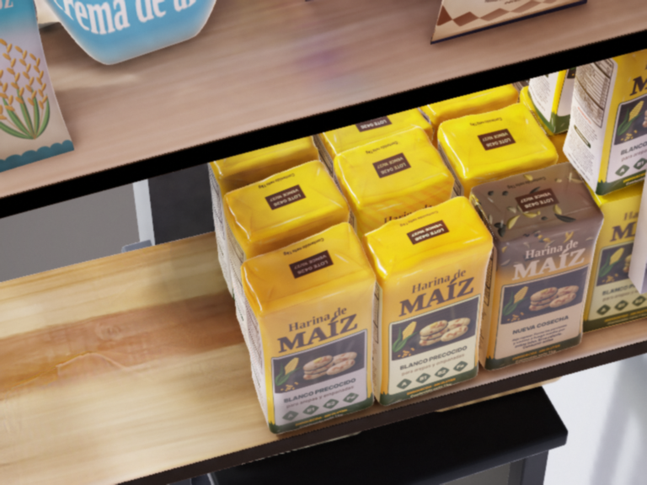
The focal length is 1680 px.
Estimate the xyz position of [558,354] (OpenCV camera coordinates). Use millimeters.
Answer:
(238, 113, 1695)

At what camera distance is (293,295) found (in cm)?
149.4

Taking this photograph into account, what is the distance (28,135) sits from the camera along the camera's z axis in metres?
1.290

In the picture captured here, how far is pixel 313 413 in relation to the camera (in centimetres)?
161.9

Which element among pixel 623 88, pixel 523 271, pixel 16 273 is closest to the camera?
pixel 623 88

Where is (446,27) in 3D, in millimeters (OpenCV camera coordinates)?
(98, -173, 1349)

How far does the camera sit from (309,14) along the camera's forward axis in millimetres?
1402

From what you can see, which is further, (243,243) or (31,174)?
(243,243)

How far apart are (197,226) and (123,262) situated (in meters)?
0.445

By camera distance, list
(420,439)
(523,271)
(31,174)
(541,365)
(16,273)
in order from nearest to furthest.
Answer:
(31,174) < (523,271) < (541,365) < (420,439) < (16,273)

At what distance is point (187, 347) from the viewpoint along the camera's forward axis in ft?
5.590

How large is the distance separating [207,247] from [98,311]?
140 mm

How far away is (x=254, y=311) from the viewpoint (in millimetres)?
1501

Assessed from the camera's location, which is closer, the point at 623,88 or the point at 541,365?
the point at 623,88

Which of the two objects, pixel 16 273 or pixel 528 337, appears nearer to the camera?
pixel 528 337

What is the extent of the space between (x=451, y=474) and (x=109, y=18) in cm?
89.5

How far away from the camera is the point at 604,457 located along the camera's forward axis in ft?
8.567

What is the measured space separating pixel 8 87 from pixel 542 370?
66.1 cm

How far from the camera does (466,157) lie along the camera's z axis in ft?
5.294

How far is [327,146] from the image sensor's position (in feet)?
5.413

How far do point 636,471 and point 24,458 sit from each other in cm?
117.2

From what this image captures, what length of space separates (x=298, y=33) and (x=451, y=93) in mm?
138

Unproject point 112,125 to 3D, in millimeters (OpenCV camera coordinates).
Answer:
(-166, -92, 1321)
